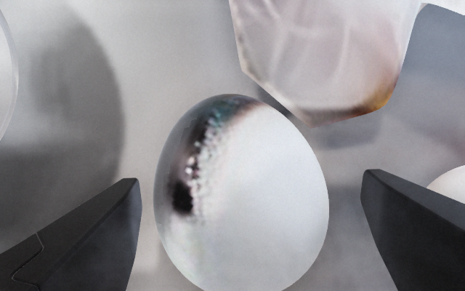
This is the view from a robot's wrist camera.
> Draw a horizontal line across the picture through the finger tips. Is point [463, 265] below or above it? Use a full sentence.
Point [463, 265] appears below the finger tips in the picture.
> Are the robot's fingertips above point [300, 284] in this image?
Yes.
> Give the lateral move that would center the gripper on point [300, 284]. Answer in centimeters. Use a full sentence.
Seen from the wrist camera, point [300, 284] is offset from the fingertips by 1.9 centimeters right.
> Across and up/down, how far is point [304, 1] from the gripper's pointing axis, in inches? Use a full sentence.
To line the gripper up with point [304, 1] in its own frame, it should move 0.5 inches right and 1.9 inches up.
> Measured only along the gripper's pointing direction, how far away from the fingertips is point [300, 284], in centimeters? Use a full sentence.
In the gripper's forward direction, the gap from the tips to point [300, 284] measures 1.0 centimeters.
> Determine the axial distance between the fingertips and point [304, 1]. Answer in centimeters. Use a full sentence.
The gripper's remaining advance to be level with point [304, 1] is 1.0 centimeters.
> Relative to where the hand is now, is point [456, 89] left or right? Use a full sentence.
The side of the gripper that point [456, 89] is on is the right.
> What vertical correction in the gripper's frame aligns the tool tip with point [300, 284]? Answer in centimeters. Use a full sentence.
The gripper's vertical error to point [300, 284], expressed in its own frame, is 4.4 centimeters down.
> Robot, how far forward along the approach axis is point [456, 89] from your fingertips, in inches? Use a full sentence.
For the fingertips to be even with point [456, 89], the arm must advance 1.6 inches.
